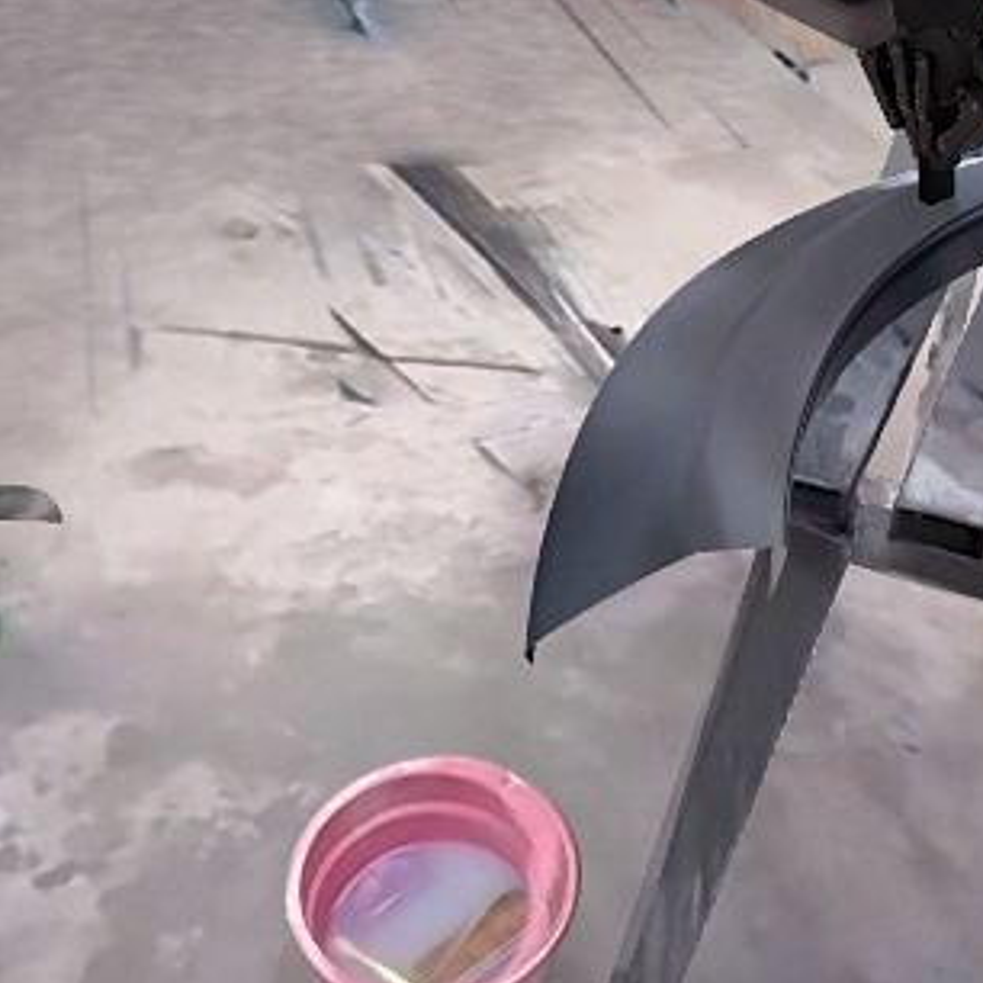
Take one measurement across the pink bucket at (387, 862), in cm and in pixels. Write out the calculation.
Real span ≈ 27.2 cm
Edge pixels: (289, 867), (549, 964)
Span in the image = √((549 − 289)² + (964 − 867)²) = 278 px
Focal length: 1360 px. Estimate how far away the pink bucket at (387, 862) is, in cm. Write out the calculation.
Distance = focal length × real span / span in the image = 1360 × 27.2 / 278 = 133.1 cm
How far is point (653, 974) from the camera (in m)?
1.04
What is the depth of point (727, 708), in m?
0.85
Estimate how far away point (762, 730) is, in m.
0.85
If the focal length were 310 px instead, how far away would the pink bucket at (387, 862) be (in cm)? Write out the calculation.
Distance = focal length × real span / span in the image = 310 × 27.2 / 278 = 30.3 cm
